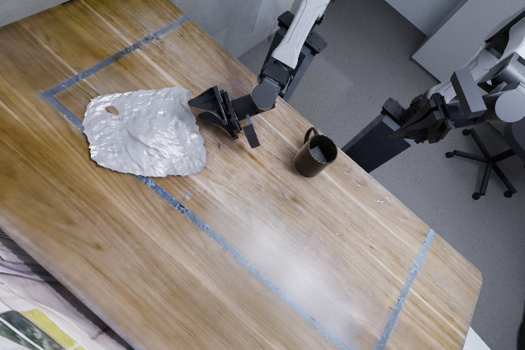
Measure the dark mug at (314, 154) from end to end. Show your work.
True span ≈ 13.4 cm
Endpoints: (300, 174), (327, 136)
Span in pixels = sqrt((327 - 300)^2 + (174 - 136)^2) = 47 px
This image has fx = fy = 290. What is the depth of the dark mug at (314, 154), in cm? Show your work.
Distance = focal length * true span / span in pixels = 290 * 13.4 / 47 = 82.7 cm
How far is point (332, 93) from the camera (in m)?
2.203
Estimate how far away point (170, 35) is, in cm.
90.0
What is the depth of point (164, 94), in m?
0.815
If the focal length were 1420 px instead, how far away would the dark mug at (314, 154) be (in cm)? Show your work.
Distance = focal length * true span / span in pixels = 1420 * 13.4 / 47 = 404.9 cm
